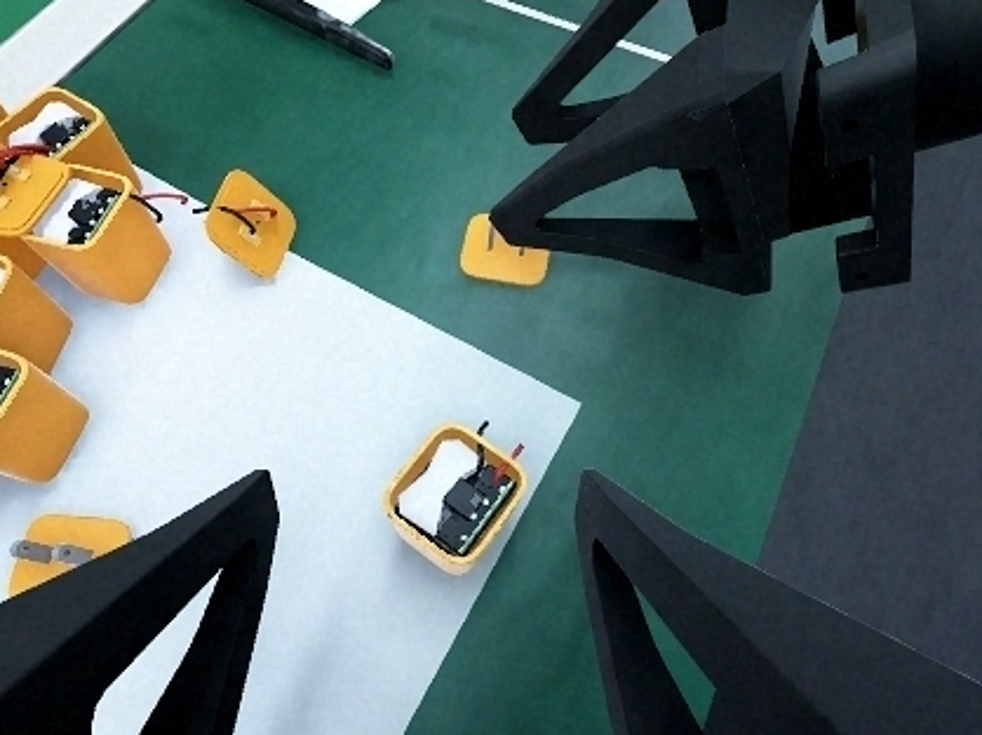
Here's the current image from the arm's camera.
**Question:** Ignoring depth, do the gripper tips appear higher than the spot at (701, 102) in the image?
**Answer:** no

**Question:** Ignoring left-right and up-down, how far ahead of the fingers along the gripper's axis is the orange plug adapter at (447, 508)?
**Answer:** 2.6 cm

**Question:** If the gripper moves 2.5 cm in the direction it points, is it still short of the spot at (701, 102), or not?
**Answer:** yes

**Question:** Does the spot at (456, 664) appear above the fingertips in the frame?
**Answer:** no

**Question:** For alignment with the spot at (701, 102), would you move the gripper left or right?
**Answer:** right

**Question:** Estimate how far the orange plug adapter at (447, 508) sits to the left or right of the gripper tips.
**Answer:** 0.5 cm right

